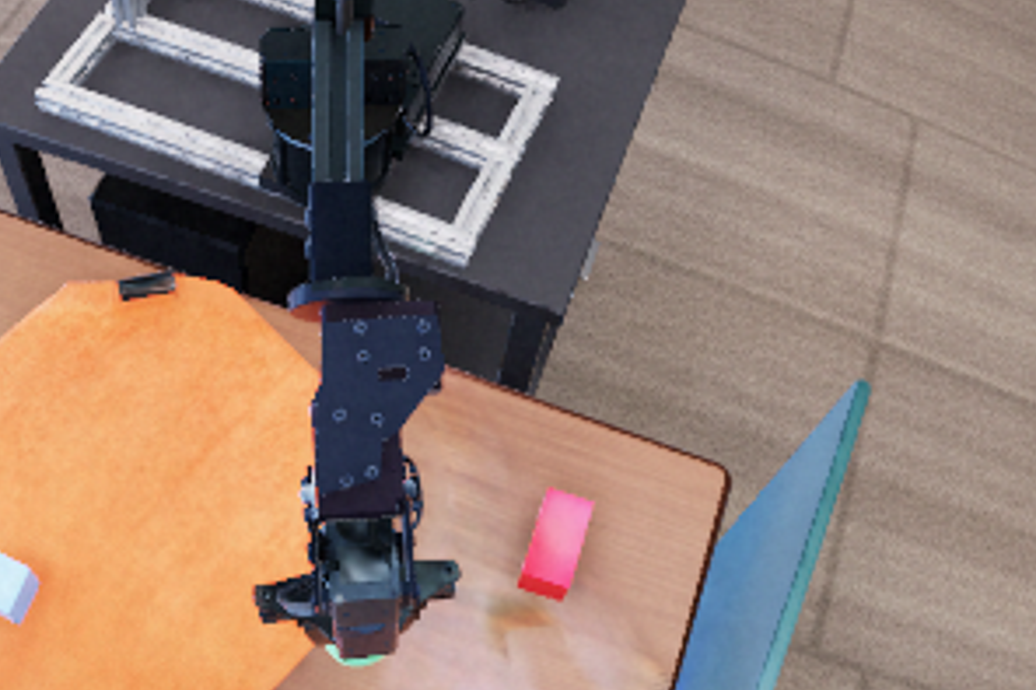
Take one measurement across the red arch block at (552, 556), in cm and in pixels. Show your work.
Physical span: about 6.4 cm
Opposite edges: (540, 594), (572, 493)
Apparent span = sqrt((572 - 540)^2 + (594 - 493)^2) = 106 px
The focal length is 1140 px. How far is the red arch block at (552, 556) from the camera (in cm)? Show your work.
Distance from the camera = focal length * physical span / apparent span = 1140 * 6.4 / 106 = 68.8 cm
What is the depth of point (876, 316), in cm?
172.3
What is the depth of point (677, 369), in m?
1.591
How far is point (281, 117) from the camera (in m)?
0.698
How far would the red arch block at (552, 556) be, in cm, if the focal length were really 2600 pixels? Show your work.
Distance from the camera = focal length * physical span / apparent span = 2600 * 6.4 / 106 = 157.0 cm
